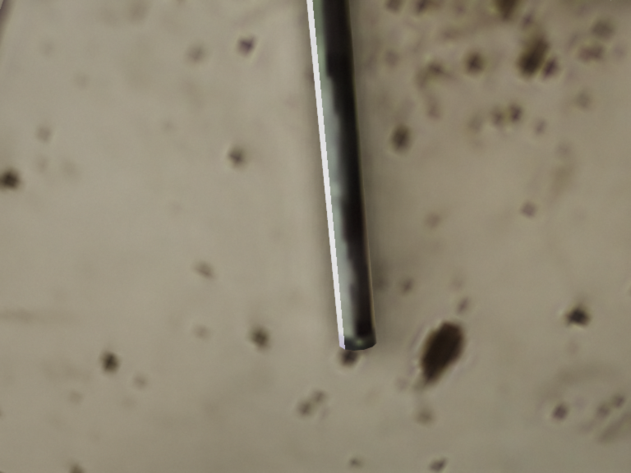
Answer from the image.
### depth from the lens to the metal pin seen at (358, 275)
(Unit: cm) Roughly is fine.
about 16 cm

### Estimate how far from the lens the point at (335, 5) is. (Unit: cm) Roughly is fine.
about 14 cm

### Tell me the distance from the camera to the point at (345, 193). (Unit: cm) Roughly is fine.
about 15 cm

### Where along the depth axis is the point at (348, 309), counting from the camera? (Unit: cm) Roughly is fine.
about 16 cm

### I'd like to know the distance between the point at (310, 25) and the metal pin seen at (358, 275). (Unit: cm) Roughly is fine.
about 6 cm

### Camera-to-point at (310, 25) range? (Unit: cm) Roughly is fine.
about 15 cm

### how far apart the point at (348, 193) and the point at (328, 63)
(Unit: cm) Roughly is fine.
about 3 cm

